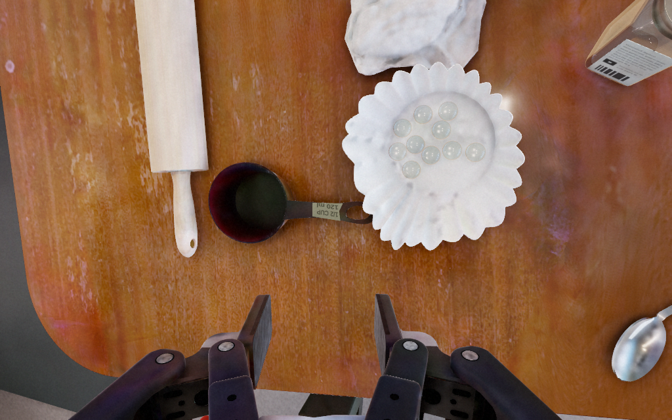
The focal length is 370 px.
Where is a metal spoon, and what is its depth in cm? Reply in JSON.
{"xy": [646, 346], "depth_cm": 32.7}
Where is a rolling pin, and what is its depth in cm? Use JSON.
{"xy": [166, 124], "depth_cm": 37.0}
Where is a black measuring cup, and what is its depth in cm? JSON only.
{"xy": [254, 216], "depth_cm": 41.4}
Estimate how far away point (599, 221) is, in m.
0.331
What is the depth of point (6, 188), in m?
1.525
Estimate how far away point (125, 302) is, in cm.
47.4
